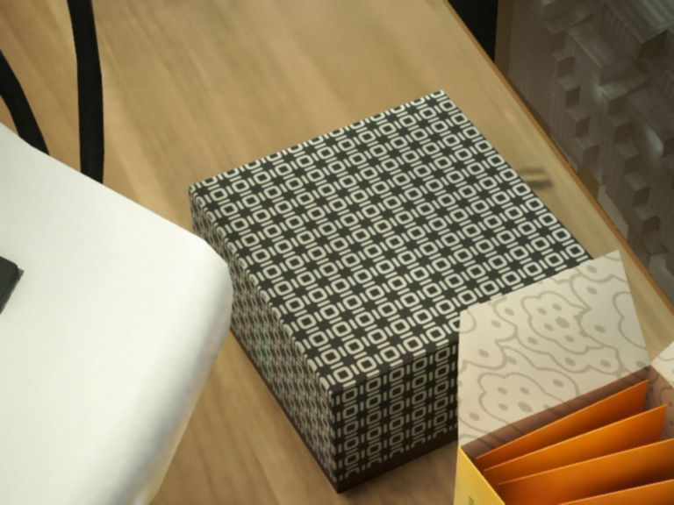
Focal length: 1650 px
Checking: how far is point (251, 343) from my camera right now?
about 58.9 centimetres

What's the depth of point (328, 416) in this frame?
about 53.4 centimetres

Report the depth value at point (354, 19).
about 74.7 centimetres

